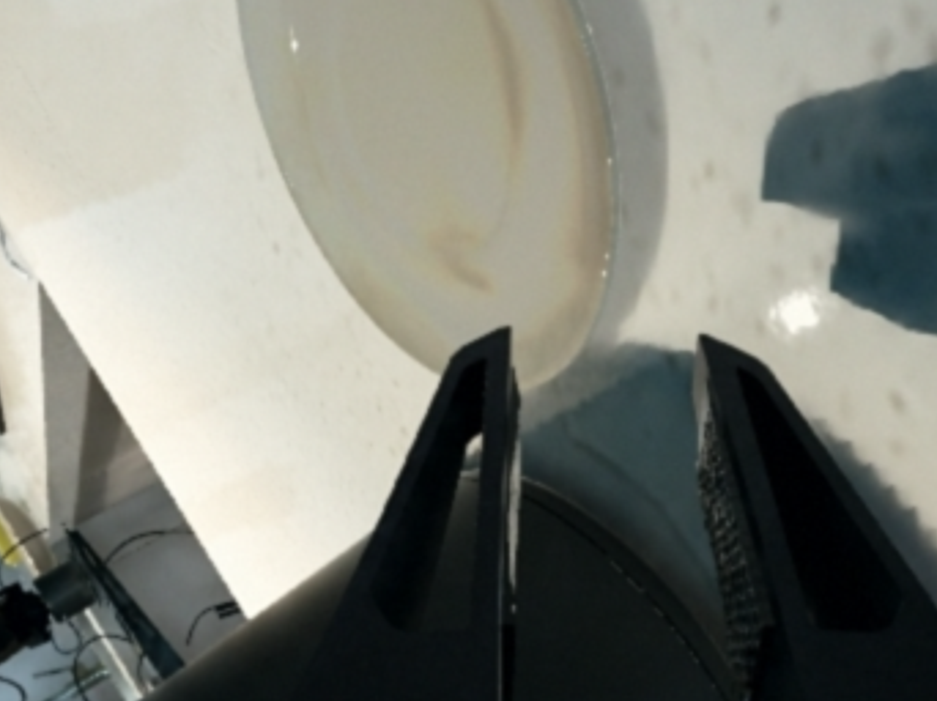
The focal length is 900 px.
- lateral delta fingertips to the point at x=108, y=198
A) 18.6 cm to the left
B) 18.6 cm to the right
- A)
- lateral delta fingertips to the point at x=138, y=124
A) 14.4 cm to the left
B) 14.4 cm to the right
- A)
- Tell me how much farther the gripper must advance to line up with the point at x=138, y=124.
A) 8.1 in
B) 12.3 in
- A)
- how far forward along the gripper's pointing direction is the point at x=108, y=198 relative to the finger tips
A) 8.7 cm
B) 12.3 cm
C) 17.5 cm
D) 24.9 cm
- D)
